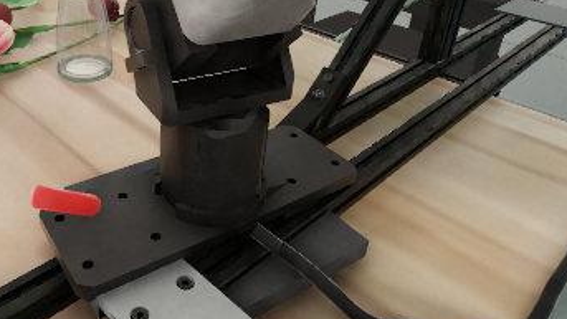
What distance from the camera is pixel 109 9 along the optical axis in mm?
593

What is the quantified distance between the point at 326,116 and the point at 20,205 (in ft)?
0.784

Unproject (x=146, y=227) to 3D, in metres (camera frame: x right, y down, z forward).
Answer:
(-0.077, 0.038, 0.290)

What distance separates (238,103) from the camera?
0.912 ft

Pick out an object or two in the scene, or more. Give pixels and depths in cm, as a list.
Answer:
- clear glass vase [83, 45]: 46.2 cm

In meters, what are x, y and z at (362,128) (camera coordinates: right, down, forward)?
(0.066, -0.030, 0.484)

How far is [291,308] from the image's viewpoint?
308 millimetres

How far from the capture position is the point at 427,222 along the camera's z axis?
1.276 feet

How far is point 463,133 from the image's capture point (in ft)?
1.641

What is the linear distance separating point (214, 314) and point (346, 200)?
15.0cm

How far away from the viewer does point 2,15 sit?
0.546 meters

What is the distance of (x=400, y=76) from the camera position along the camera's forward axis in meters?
0.548

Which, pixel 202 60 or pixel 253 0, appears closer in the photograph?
pixel 253 0

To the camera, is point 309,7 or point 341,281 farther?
point 341,281

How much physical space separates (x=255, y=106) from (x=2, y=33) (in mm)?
373

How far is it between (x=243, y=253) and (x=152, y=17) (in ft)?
0.480

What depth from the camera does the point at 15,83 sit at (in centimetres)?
46.8

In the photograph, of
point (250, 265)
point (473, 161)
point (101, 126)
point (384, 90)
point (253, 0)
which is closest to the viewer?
point (253, 0)
